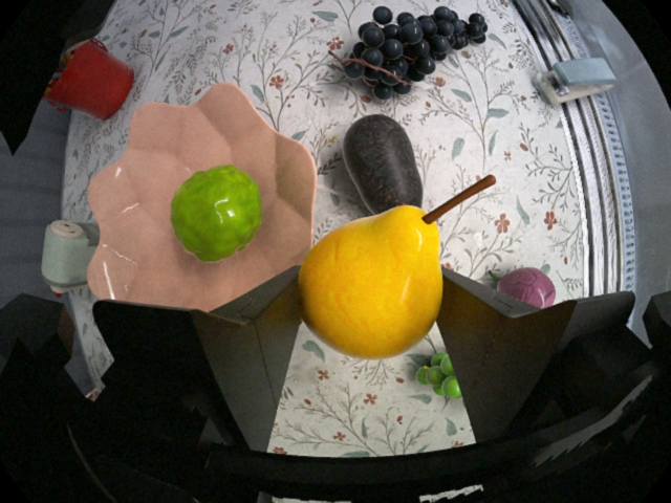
The yellow fruit near (x=351, y=286) appears at a camera distance of 7.8 centimeters.
Seen from the camera, the light blue stapler near (x=592, y=82) lies at a depth of 17.1 centimeters.
The red pencil cup near (x=98, y=88) has a depth from the camera of 20.3 centimeters.
Seen from the camera, the surface at (x=381, y=257) lies at a depth of 7.6 centimeters.
The green round fruit near (x=231, y=208) is at a depth of 17.5 centimeters.
